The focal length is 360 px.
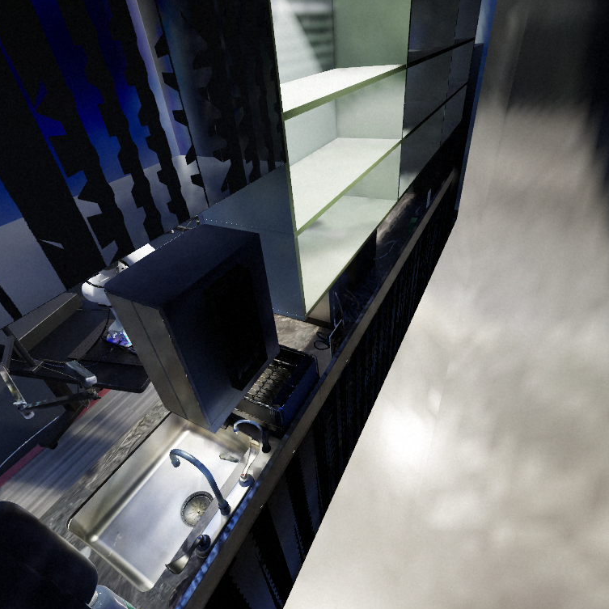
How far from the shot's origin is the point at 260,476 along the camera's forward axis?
1096mm

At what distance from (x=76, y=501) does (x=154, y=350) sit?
842 mm

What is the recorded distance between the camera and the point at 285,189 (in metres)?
0.861

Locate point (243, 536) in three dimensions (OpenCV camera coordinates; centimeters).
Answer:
(-18.0, 68.8, 106.1)

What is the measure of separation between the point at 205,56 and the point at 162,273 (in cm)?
38.7

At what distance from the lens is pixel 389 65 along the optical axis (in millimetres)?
1437

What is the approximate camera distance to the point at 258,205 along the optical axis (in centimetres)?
93.0

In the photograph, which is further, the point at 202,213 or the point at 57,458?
the point at 57,458

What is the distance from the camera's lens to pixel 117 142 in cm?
79.8

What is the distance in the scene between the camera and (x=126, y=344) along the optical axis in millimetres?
1802

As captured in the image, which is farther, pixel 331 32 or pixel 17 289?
pixel 331 32

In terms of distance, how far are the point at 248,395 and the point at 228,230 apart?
0.815m

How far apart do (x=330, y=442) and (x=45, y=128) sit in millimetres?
1561

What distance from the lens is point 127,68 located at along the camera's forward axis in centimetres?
44.8

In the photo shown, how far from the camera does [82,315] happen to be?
211.0cm

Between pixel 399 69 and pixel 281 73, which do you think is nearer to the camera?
pixel 281 73

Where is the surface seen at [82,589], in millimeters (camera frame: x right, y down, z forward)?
(-375, 481, 606)

